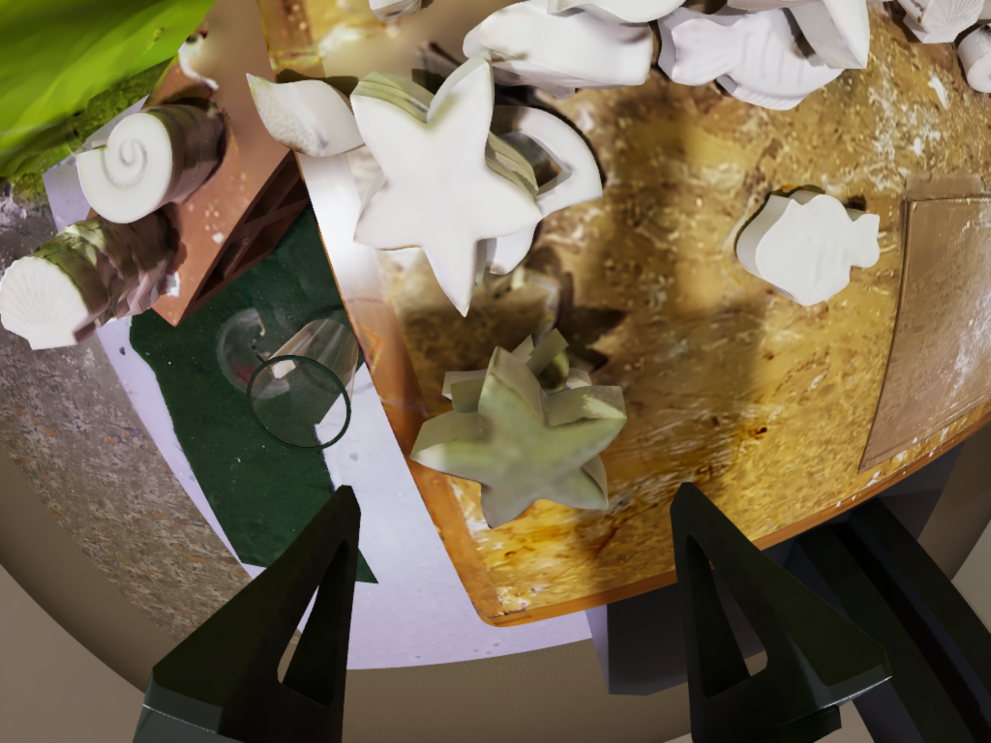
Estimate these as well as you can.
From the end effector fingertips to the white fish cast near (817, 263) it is 158 mm.
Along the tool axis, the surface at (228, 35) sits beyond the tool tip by 213 mm.
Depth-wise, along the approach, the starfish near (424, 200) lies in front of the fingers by 33 mm.
